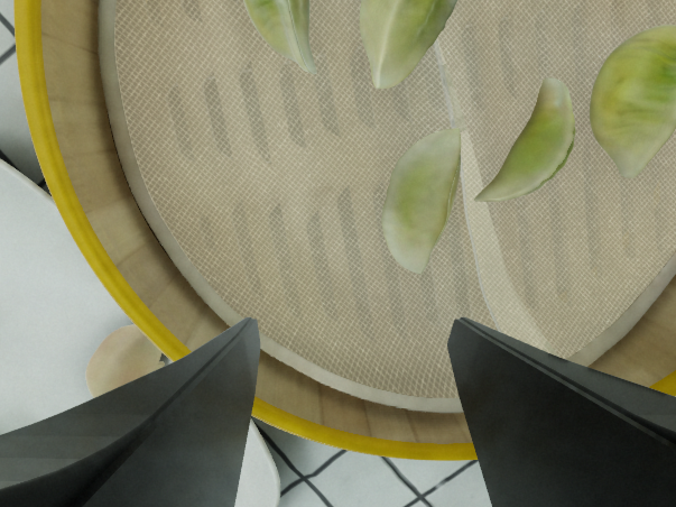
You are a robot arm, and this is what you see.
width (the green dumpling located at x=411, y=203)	25 millimeters.
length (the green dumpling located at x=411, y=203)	49 millimeters.
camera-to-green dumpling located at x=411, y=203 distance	167 millimeters.
